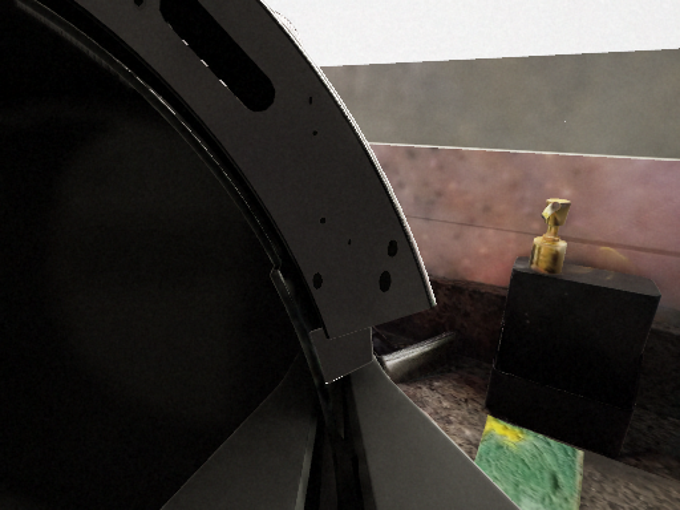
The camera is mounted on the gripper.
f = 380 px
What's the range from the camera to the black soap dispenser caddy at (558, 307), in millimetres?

348

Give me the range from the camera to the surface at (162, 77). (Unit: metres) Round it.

0.06

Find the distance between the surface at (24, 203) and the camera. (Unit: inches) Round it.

7

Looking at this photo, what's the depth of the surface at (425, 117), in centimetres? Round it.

47

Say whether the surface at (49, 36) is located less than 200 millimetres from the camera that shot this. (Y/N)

Y

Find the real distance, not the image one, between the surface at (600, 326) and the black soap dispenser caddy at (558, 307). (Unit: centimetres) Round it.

4

